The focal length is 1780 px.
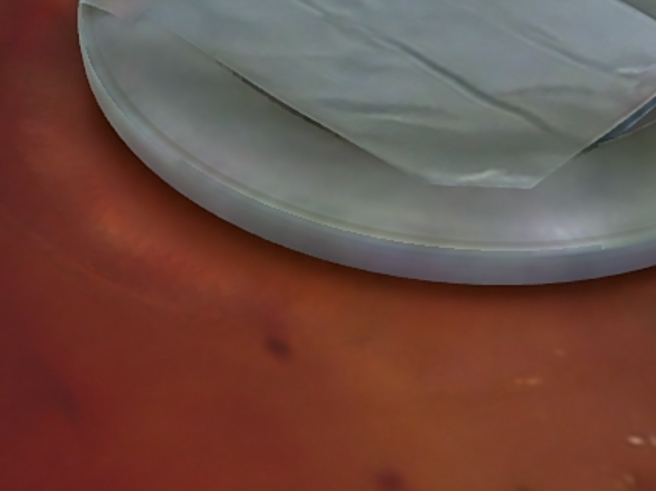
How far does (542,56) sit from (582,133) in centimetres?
4.0

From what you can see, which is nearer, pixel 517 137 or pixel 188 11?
pixel 517 137

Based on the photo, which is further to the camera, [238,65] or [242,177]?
[238,65]

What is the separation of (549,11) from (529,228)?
0.107 metres

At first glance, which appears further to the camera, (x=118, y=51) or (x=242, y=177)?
(x=118, y=51)

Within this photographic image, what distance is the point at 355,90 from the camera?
1.727 feet

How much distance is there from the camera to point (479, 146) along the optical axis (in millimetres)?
507

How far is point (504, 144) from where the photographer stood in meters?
0.508

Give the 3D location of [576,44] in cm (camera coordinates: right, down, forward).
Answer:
(7.6, -6.2, 55.0)

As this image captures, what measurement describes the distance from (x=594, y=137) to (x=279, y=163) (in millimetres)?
92

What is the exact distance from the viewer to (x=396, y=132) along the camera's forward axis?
51.0cm

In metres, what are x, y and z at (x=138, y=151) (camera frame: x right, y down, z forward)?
(-0.055, -0.027, 0.517)

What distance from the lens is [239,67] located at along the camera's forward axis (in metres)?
0.528

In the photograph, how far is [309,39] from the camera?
545 mm

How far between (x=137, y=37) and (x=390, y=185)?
0.099 m

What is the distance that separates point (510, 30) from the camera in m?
0.554

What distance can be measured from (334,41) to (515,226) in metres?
0.098

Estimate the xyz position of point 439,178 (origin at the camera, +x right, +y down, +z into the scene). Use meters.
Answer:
(0.031, -0.018, 0.491)

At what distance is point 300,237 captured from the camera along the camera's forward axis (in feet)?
1.600

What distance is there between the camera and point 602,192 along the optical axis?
1.610 ft

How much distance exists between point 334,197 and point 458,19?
0.099 m
